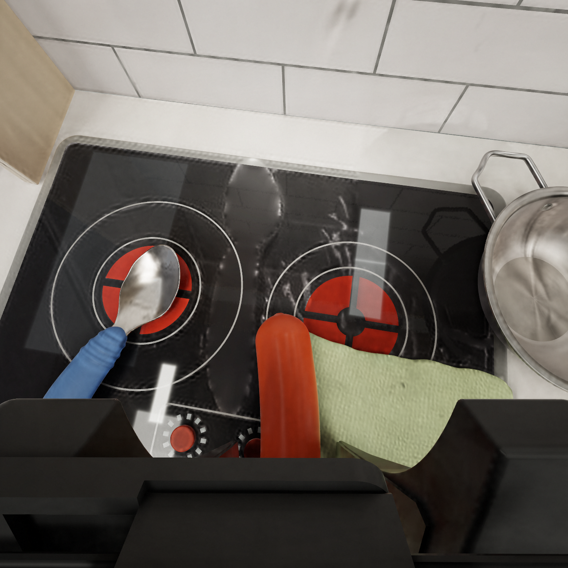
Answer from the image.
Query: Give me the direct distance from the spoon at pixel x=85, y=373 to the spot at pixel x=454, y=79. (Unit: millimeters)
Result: 237 millimeters
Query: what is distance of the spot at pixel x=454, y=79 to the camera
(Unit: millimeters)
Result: 166 millimeters
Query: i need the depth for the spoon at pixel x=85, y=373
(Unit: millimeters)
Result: 152 millimeters
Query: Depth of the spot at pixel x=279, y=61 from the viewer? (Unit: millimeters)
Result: 172 millimeters
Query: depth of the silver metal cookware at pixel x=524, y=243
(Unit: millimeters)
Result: 175 millimeters
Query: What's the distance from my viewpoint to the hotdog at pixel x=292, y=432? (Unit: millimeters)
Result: 130 millimeters
